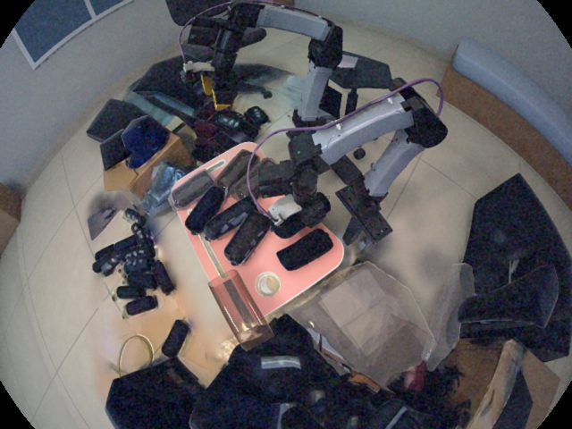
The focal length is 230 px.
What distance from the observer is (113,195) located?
1140 mm

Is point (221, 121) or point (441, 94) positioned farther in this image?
point (221, 121)

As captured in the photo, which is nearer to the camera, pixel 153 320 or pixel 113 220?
pixel 153 320

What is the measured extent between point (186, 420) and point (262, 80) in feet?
6.61

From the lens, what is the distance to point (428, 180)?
3.434 feet

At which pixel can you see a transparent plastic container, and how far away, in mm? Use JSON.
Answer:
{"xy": [234, 295], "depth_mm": 547}

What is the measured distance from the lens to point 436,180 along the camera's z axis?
3.435 feet

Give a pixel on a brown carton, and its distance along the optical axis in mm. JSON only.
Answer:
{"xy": [476, 372], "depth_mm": 431}

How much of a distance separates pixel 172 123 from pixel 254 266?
3.488 ft

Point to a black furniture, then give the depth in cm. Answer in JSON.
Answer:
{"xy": [377, 76], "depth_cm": 73.2}

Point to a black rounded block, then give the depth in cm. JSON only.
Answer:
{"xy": [301, 254], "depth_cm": 60.2}

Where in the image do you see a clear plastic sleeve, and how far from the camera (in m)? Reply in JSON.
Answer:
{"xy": [398, 349], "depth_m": 0.628}

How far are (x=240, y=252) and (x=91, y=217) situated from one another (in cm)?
119.1

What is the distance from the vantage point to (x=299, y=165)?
0.40 m

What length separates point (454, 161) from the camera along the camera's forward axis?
110.2 centimetres

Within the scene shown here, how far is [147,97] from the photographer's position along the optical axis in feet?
4.94

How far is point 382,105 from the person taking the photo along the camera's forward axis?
0.33 m

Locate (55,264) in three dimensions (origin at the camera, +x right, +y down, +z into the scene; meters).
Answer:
(-1.551, 0.334, 0.945)

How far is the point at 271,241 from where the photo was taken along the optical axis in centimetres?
68.2

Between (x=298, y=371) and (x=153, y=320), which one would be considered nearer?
(x=298, y=371)

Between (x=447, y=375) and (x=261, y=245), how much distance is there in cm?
84.6

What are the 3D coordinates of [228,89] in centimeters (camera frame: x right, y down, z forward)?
(-13.4, -28.9, 46.3)
